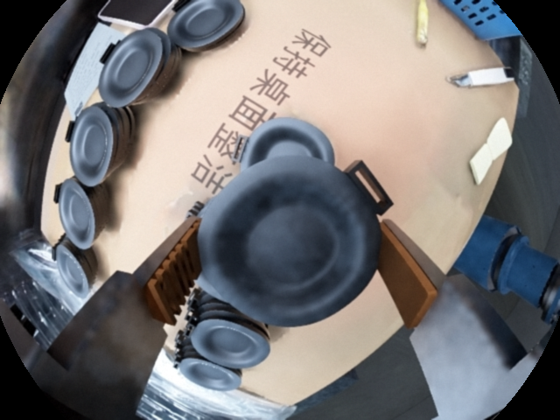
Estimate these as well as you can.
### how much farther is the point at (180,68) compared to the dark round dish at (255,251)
5 cm

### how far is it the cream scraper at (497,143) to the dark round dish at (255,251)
26 cm

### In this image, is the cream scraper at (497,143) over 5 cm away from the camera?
yep

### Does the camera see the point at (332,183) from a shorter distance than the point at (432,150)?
yep

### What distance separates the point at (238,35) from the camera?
12 cm

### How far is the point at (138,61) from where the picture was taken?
10 cm

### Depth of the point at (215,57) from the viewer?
13 cm

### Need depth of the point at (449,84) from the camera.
12 cm

